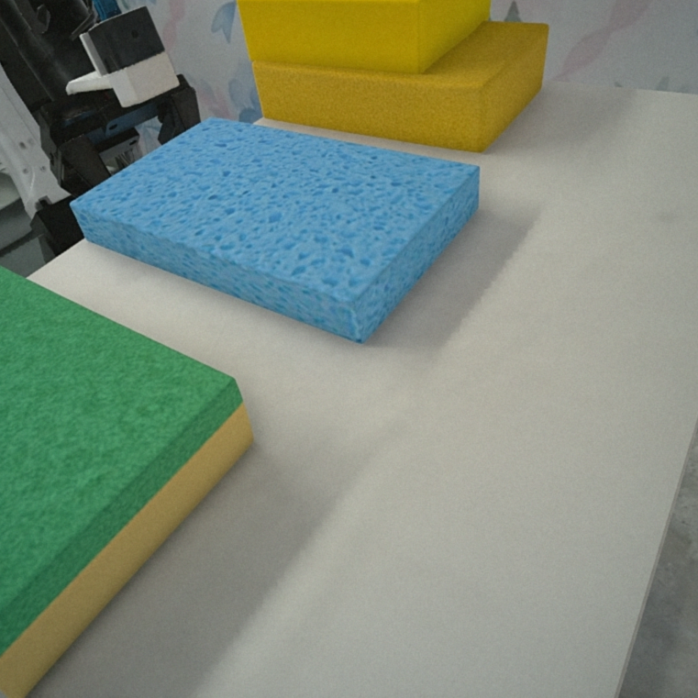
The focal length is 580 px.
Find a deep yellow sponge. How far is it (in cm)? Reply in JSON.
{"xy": [486, 92], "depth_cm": 20.7}
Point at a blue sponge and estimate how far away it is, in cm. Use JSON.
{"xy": [332, 220], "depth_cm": 17.3}
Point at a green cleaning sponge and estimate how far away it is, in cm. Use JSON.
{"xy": [7, 421], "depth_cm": 12.4}
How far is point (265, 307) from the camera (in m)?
0.171
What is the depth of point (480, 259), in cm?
17.6
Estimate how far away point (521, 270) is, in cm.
16.9
